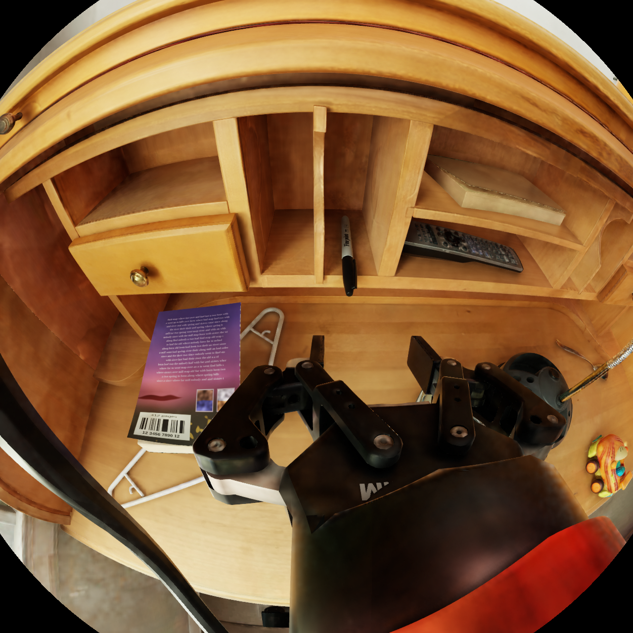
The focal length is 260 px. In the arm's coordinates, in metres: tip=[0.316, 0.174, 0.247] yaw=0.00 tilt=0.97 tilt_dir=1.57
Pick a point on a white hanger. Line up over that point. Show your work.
White hanger: pixel (279, 328)
Where the gripper would land: (339, 423)
Offset right in the picture ≈ -0.088 m
Offset up in the picture ≈ 0.147 m
Picture right, in the arm's axes = (cos(yaw), sin(yaw)) = (cos(0.00), sin(0.00)) = (1.000, 0.000)
Picture up, in the arm's axes = (-sin(yaw), cos(yaw)) = (0.000, 1.000)
Move = offset right × picture right + offset up × picture up = -0.088 × (1.000, 0.000) + 0.147 × (0.000, 1.000) = (-0.088, 0.147) m
Target = tip + move = (0.316, 0.174) + (-0.088, 0.147) = (0.228, 0.321) m
Length of the move = √((-0.088)² + 0.147²) = 0.171 m
Lined up before moving (within 0.02 m)? 0.171 ≥ 0.02, so no
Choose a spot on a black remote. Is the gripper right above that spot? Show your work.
Black remote: pixel (468, 248)
Where the gripper would land: (339, 423)
Offset right in the picture ≈ 0.150 m
Offset up in the picture ≈ 0.143 m
Picture right, in the arm's axes = (cos(yaw), sin(yaw)) = (cos(0.00), sin(0.00)) = (1.000, 0.000)
Picture up, in the arm's axes = (-sin(yaw), cos(yaw)) = (0.000, 1.000)
Move = offset right × picture right + offset up × picture up = 0.150 × (1.000, 0.000) + 0.143 × (0.000, 1.000) = (0.150, 0.143) m
Target = tip + move = (0.316, 0.174) + (0.150, 0.143) = (0.466, 0.317) m
Length of the move = √(0.150² + 0.143²) = 0.207 m
Lined up (within 0.02 m)? 0.207 ≥ 0.02, so no
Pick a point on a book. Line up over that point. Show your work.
Book: pixel (493, 181)
Where the gripper would land: (339, 423)
Offset right in the picture ≈ 0.169 m
Offset up in the picture ≈ 0.173 m
Picture right, in the arm's axes = (cos(yaw), sin(yaw)) = (cos(0.00), sin(0.00)) = (1.000, 0.000)
Picture up, in the arm's axes = (-sin(yaw), cos(yaw)) = (0.000, 1.000)
Move = offset right × picture right + offset up × picture up = 0.169 × (1.000, 0.000) + 0.173 × (0.000, 1.000) = (0.169, 0.173) m
Target = tip + move = (0.316, 0.174) + (0.169, 0.173) = (0.485, 0.347) m
Length of the move = √(0.169² + 0.173²) = 0.242 m
Lined up before moving (within 0.02 m)? 0.242 ≥ 0.02, so no
